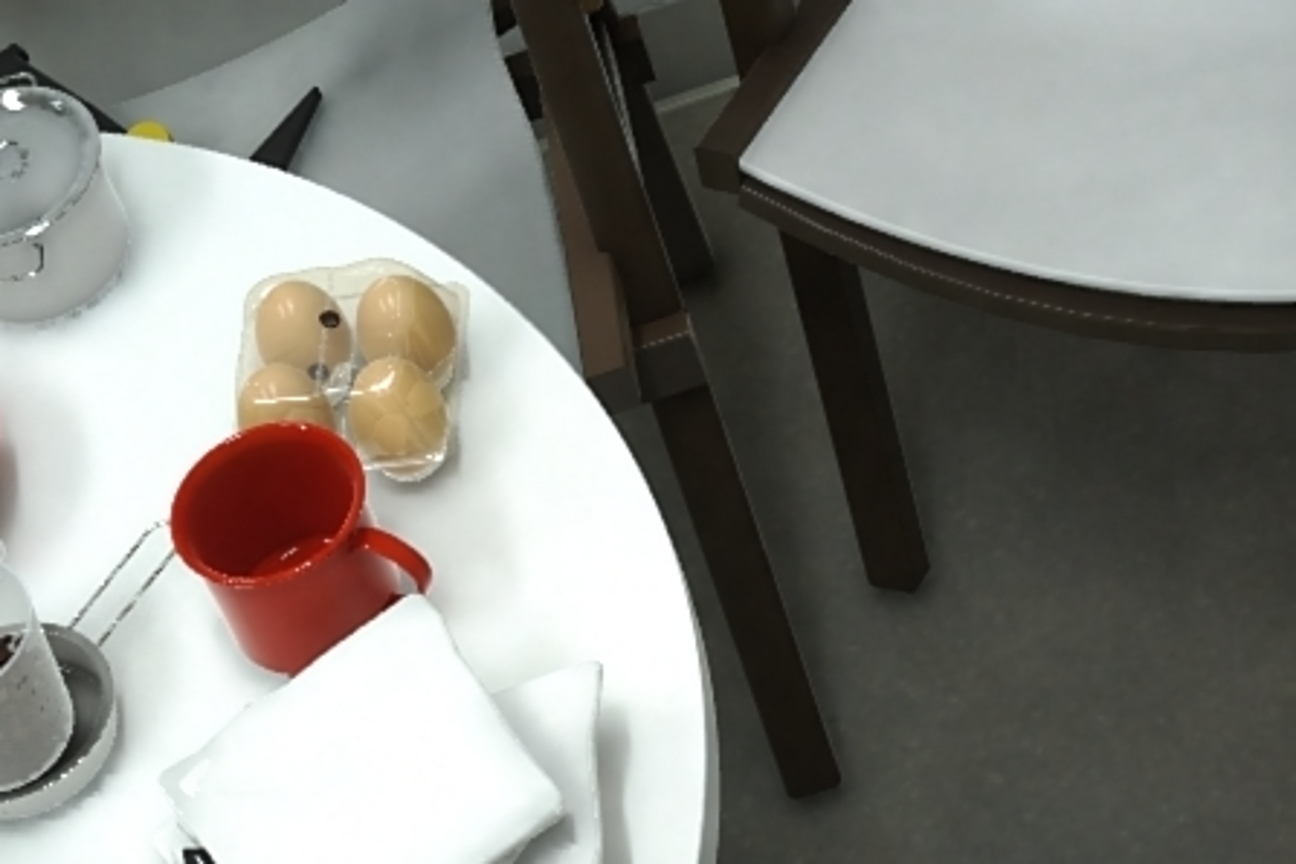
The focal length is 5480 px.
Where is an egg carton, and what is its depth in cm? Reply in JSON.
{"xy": [381, 308], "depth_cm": 248.8}
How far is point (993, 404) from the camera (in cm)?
337.3
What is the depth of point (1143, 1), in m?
3.00
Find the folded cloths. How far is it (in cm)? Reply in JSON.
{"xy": [378, 830], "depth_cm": 231.5}
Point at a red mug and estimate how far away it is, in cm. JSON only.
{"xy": [279, 500], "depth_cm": 248.9}
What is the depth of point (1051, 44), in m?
3.00
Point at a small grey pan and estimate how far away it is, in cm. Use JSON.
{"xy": [97, 734], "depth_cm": 245.8}
